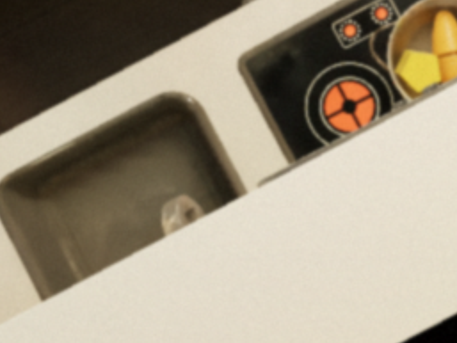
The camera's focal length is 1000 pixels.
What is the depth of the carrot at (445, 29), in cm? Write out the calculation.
Actual size ~ 4.7 cm
Opposite edges: (442, 10), (451, 54)
Size in pixels = sqrt((451 - 442)**2 + (54 - 10)**2) = 45 px
Distance = focal length * actual size / size in pixels = 1000 * 4.7 / 45 = 104.4 cm
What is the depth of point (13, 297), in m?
1.04
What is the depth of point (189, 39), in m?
1.04
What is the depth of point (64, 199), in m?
1.10
